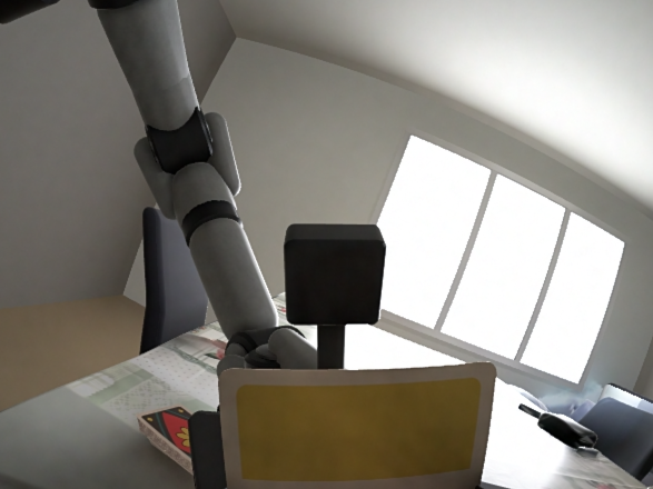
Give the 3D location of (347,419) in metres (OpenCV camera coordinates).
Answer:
(0.004, 0.033, 0.066)

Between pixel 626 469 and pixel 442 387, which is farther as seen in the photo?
pixel 626 469

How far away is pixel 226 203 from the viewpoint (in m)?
0.383

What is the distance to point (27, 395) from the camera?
3.688 ft

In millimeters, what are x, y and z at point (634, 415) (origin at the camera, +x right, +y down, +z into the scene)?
(1006, 548, 854)

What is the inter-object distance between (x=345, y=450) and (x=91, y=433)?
251mm

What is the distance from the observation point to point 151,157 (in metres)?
0.393

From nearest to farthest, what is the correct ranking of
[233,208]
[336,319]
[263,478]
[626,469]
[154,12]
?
[263,478] → [336,319] → [154,12] → [233,208] → [626,469]

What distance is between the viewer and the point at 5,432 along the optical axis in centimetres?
16.0

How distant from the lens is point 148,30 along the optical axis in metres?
0.281

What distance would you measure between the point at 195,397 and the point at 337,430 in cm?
34.5

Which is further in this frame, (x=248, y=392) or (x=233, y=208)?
(x=233, y=208)

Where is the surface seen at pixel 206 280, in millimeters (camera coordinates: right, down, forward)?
(-112, 34, 340)

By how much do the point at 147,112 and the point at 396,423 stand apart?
1.305 ft

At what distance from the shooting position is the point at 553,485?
417 mm

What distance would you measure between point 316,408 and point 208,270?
0.963 ft

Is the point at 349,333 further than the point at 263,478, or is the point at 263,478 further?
the point at 349,333

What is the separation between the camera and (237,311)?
1.033ft

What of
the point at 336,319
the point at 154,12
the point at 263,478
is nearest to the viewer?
the point at 263,478

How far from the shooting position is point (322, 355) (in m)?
0.174

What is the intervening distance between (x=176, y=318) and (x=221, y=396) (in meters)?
1.091

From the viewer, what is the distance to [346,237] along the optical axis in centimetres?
15.2
